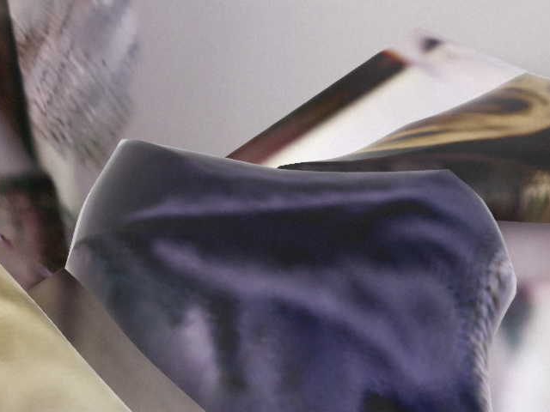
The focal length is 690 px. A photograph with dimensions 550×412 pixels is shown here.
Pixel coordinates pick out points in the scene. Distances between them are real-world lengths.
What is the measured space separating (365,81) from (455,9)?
6.4cm

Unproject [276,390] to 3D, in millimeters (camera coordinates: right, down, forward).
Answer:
(0, 39, 144)

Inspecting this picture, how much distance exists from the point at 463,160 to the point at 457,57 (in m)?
0.12

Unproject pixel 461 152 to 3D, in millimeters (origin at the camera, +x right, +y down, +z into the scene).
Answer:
(58, -17, 215)

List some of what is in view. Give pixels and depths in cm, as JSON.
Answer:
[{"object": "dark cloth", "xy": [201, 257], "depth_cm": 16.1}]

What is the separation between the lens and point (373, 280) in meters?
0.17

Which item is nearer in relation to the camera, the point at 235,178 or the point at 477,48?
the point at 235,178

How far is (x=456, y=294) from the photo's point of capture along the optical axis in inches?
6.67

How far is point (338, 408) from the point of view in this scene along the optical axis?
0.14m

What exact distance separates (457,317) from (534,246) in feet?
0.25

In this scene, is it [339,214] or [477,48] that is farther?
[477,48]

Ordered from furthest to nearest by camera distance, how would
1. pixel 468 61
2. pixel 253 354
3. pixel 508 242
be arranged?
pixel 468 61 → pixel 508 242 → pixel 253 354

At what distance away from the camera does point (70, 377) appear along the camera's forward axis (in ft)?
0.47

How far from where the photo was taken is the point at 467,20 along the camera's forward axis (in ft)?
1.04

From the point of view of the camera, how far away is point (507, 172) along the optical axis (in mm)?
210

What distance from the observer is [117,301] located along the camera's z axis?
157mm

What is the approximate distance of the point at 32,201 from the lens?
0.71m
